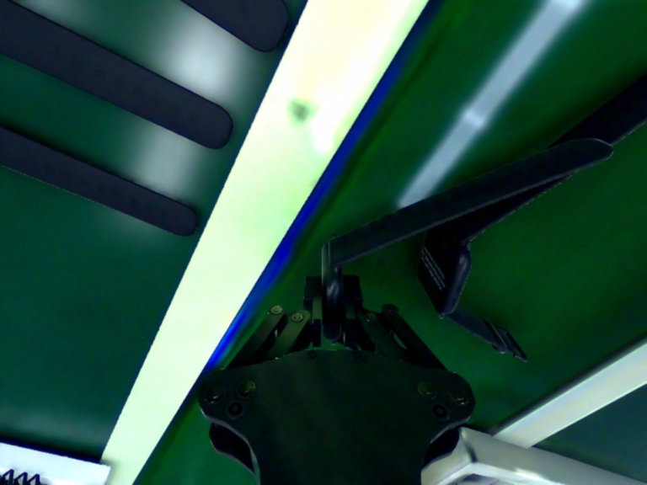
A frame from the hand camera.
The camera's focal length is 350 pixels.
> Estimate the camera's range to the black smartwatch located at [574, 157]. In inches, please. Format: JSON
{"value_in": 5.4}
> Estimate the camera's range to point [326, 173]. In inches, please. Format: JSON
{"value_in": 7.0}
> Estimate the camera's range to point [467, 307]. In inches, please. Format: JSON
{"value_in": 9.1}
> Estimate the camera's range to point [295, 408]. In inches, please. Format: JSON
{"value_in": 4.3}
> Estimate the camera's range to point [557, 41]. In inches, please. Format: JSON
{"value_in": 5.7}
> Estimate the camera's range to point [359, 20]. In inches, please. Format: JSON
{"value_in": 5.4}
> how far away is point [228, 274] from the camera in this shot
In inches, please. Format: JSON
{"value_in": 8.2}
